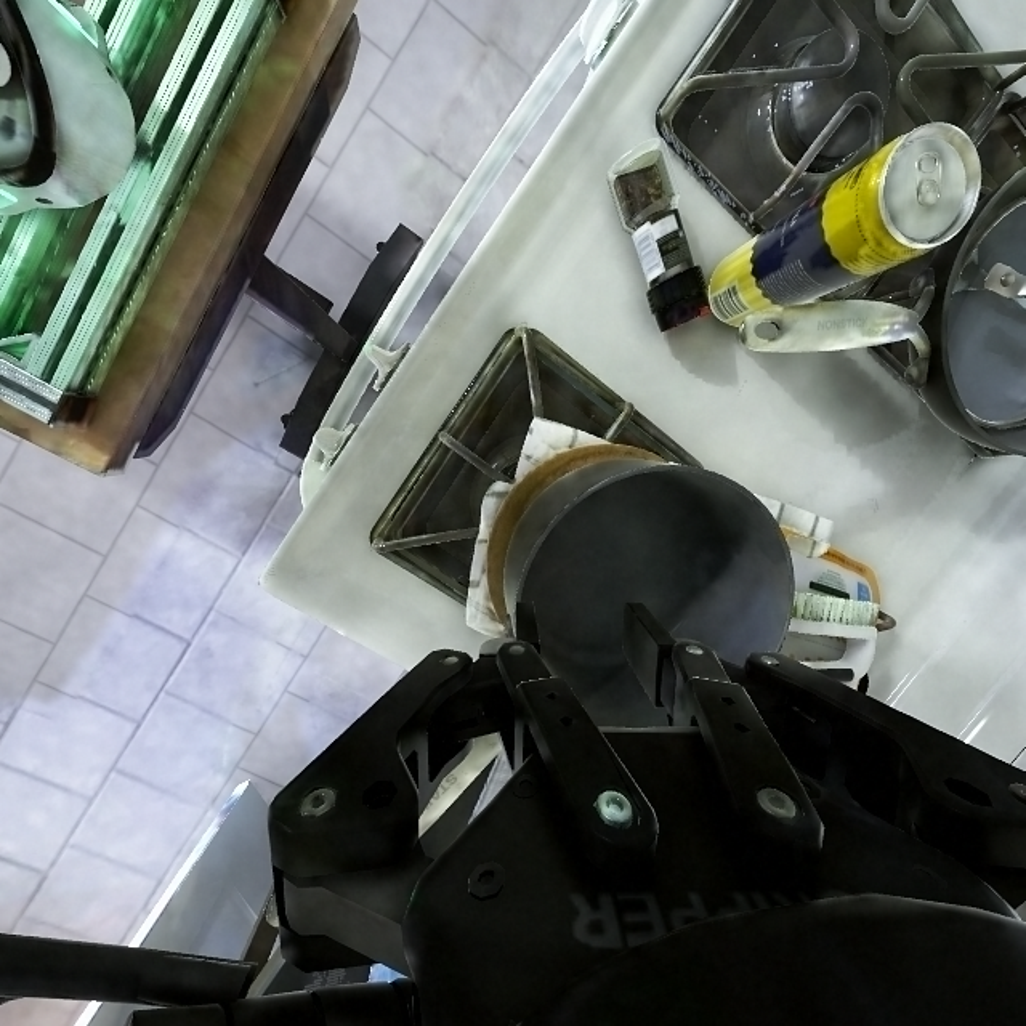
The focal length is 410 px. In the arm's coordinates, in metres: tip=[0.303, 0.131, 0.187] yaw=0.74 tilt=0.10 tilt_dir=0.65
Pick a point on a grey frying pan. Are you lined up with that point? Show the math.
Grey frying pan: at (803, 334)
Going straight down, the gripper lands at: (526, 544)
Error right in the picture ≈ 0.146 m
Error up in the picture ≈ 0.135 m
Picture right, in the arm's axes = (cos(yaw), sin(yaw)) = (cos(0.74), sin(0.74)) = (0.738, 0.674)
Picture up, in the arm's axes = (-sin(yaw), cos(yaw)) = (-0.674, 0.738)
Move = error right × picture right + error up × picture up = 0.146 × (0.738, 0.674) + 0.135 × (-0.674, 0.738) = (0.017, 0.198) m
Goal = tip + move = (0.303, 0.131) + (0.017, 0.198) = (0.320, 0.329) m
Length of the move = √(0.017² + 0.198²) = 0.199 m
Lined up (within 0.02 m)? 0.199 ≥ 0.02, so no
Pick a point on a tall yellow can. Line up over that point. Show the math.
Tall yellow can: at (911, 201)
Going straight down, the gripper lands at: (526, 544)
Error right in the picture ≈ 0.171 m
Error up in the picture ≈ 0.190 m
Picture right, in the arm's axes = (cos(yaw), sin(yaw)) = (cos(0.74), sin(0.74)) = (0.738, 0.674)
Picture up, in the arm's axes = (-sin(yaw), cos(yaw)) = (-0.674, 0.738)
Move = error right × picture right + error up × picture up = 0.171 × (0.738, 0.674) + 0.190 × (-0.674, 0.738) = (-0.002, 0.255) m
Goal = tip + move = (0.303, 0.131) + (-0.002, 0.255) = (0.301, 0.386) m
Length of the move = √((-0.002)² + 0.255²) = 0.255 m
Lined up already (within 0.02 m)? 0.255 ≥ 0.02, so no
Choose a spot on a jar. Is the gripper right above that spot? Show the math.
Jar: at (667, 262)
Going straight down, the gripper lands at: (526, 544)
Error right in the picture ≈ 0.101 m
Error up in the picture ≈ 0.201 m
Picture right, in the arm's axes = (cos(yaw), sin(yaw)) = (cos(0.74), sin(0.74)) = (0.738, 0.674)
Picture up, in the arm's axes = (-sin(yaw), cos(yaw)) = (-0.674, 0.738)
Move = error right × picture right + error up × picture up = 0.101 × (0.738, 0.674) + 0.201 × (-0.674, 0.738) = (-0.061, 0.216) m
Goal = tip + move = (0.303, 0.131) + (-0.061, 0.216) = (0.242, 0.347) m
Length of the move = √((-0.061)² + 0.216²) = 0.224 m
Lined up (within 0.02 m)? 0.224 ≥ 0.02, so no
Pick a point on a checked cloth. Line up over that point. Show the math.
Checked cloth: at (549, 441)
Going straight down, the gripper lands at: (526, 544)
Error right in the picture ≈ 0.019 m
Error up in the picture ≈ 0.074 m
Picture right, in the arm's axes = (cos(yaw), sin(yaw)) = (cos(0.74), sin(0.74)) = (0.738, 0.674)
Picture up, in the arm's axes = (-sin(yaw), cos(yaw)) = (-0.674, 0.738)
Move = error right × picture right + error up × picture up = 0.019 × (0.738, 0.674) + 0.074 × (-0.674, 0.738) = (-0.036, 0.067) m
Goal = tip + move = (0.303, 0.131) + (-0.036, 0.067) = (0.267, 0.198) m
Length of the move = √((-0.036)² + 0.067²) = 0.076 m
Lined up already (within 0.02 m)? 0.076 ≥ 0.02, so no
